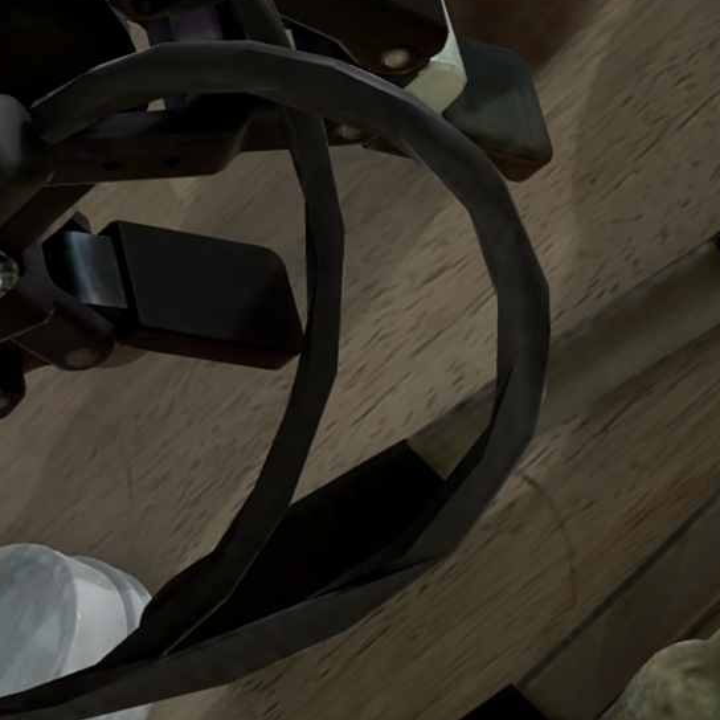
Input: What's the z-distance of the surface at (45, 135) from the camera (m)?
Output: 0.307
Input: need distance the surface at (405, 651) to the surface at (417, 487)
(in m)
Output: 0.034
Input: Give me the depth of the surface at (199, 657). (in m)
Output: 0.337
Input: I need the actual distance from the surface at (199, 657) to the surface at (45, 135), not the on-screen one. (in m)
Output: 0.065
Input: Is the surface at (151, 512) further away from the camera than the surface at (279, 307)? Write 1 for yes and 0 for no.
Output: 1
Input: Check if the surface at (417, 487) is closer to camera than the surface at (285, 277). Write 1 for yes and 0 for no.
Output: 0
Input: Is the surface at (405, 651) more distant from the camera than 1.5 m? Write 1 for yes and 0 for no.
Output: 0
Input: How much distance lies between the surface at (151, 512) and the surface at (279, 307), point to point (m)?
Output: 0.179
